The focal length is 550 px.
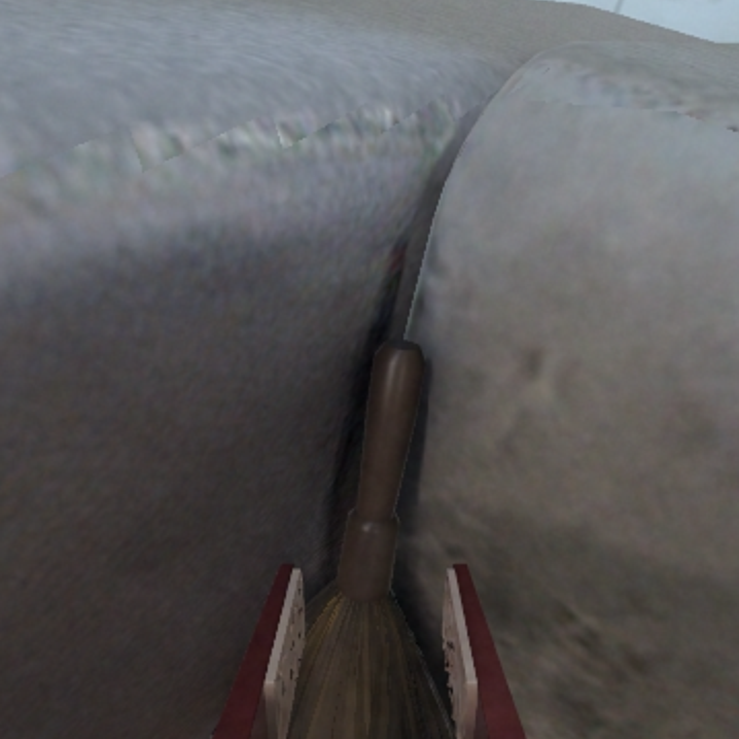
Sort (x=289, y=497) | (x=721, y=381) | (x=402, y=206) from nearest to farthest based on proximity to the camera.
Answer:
(x=721, y=381) → (x=402, y=206) → (x=289, y=497)

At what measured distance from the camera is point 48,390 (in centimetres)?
8.8

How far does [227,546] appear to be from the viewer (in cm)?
15.6

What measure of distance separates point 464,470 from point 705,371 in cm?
7.0

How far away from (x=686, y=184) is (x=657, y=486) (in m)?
0.064

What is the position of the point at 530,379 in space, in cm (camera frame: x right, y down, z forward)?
(4.0, 0.3, 13.6)

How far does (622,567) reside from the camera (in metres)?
0.137

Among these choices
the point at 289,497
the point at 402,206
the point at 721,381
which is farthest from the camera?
the point at 289,497

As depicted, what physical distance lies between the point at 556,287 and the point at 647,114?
37 millimetres

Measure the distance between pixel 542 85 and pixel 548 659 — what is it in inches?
6.26

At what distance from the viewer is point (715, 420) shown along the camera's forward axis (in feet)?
0.366

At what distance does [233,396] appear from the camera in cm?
12.4

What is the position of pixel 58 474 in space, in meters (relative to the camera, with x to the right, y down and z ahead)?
(-0.055, 0.019, 0.098)

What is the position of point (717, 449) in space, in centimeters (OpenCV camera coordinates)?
(7.3, 1.7, 11.3)

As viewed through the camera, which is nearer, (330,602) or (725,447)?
(725,447)

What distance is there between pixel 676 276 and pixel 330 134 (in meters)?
0.073

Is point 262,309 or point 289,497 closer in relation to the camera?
point 262,309

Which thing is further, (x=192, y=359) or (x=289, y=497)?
(x=289, y=497)

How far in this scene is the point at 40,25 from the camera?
106mm

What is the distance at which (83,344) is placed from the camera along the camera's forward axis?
8.9 cm

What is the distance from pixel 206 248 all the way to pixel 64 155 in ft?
0.079

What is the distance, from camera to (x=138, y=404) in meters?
0.104

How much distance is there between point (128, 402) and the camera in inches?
4.01
